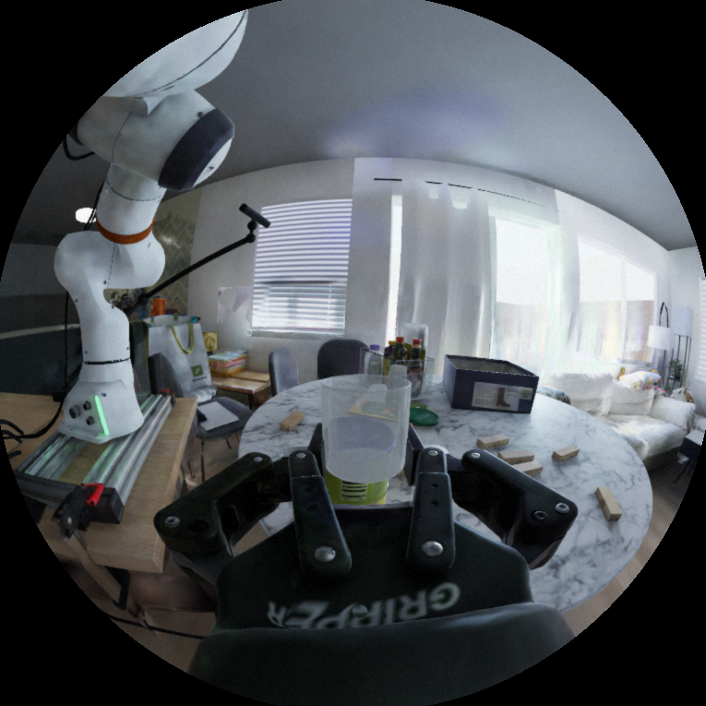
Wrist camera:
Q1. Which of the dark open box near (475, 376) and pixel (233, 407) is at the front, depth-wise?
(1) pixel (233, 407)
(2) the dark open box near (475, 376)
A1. 2

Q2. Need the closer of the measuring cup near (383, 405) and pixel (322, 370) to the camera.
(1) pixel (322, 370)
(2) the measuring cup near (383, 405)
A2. 2

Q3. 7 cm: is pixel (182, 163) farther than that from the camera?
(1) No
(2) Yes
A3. 2

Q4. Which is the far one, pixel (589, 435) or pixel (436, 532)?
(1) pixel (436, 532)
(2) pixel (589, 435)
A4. 2

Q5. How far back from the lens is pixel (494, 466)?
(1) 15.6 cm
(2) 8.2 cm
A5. 2

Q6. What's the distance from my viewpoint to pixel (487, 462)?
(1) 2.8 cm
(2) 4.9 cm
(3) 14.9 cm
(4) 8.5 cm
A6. 4

